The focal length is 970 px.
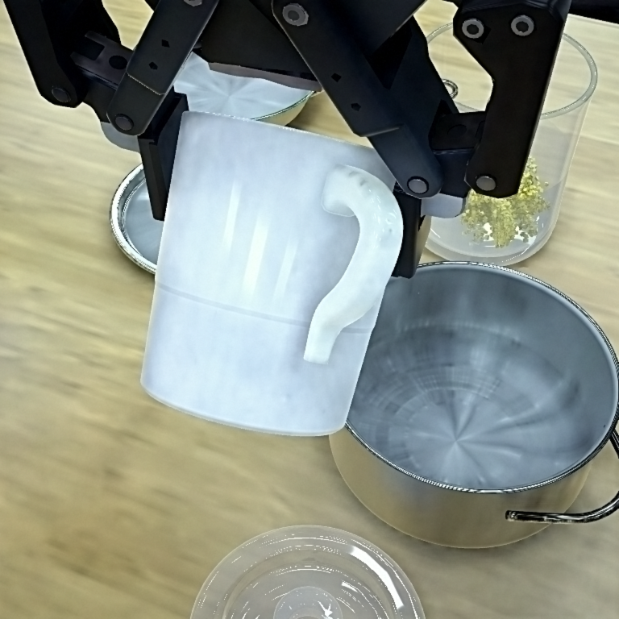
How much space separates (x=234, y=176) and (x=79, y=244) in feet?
0.92

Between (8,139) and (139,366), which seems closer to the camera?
(139,366)

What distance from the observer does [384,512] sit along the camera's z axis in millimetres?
392

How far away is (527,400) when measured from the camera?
45.0cm

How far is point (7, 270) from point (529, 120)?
1.162 feet

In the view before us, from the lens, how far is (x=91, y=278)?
0.50 meters

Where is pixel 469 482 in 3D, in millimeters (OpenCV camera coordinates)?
(69, 75, 419)

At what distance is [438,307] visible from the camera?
0.45 metres

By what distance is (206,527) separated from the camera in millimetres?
406

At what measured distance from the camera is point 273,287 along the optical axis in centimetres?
26.0

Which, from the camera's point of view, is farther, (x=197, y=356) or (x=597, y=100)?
(x=597, y=100)

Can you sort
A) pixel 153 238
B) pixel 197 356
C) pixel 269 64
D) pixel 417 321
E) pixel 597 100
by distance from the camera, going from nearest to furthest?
pixel 269 64, pixel 197 356, pixel 417 321, pixel 153 238, pixel 597 100

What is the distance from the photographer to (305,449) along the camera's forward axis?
0.43 m

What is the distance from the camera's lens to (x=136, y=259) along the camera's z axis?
0.50 meters

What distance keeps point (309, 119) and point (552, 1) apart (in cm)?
40.5

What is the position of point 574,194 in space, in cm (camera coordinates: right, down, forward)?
(15.1, -6.6, 55.2)

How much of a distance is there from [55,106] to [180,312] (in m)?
0.38
